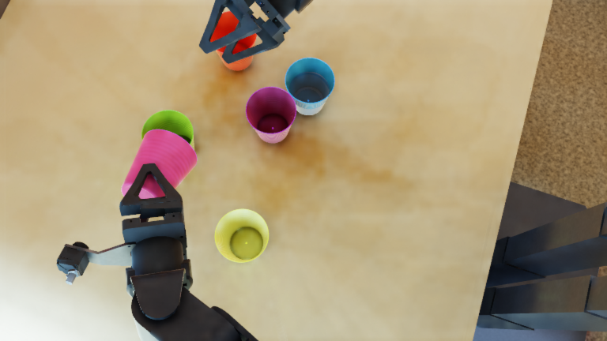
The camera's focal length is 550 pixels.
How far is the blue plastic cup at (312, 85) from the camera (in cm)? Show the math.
Physical size ≈ 8.5 cm
Edge pixels: (300, 59), (322, 107)
Size in the image = √((322 - 300)² + (107 - 59)²) = 53 px
Distance from the camera = focal length · physical size / size in the image = 550 · 8.5 / 53 = 88.2 cm
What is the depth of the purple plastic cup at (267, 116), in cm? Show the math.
Physical size ≈ 8.5 cm
Edge pixels: (258, 135), (282, 88)
Size in the image = √((282 - 258)² + (135 - 88)²) = 53 px
Distance from the camera = focal length · physical size / size in the image = 550 · 8.5 / 53 = 88.2 cm
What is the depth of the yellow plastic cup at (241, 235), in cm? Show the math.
Physical size ≈ 8.3 cm
Edge pixels: (241, 208), (241, 262)
Size in the image = 262 - 208 = 54 px
Distance from the camera = focal length · physical size / size in the image = 550 · 8.3 / 54 = 84.5 cm
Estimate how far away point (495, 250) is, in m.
1.023
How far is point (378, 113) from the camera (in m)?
0.915
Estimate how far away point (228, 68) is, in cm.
93.1
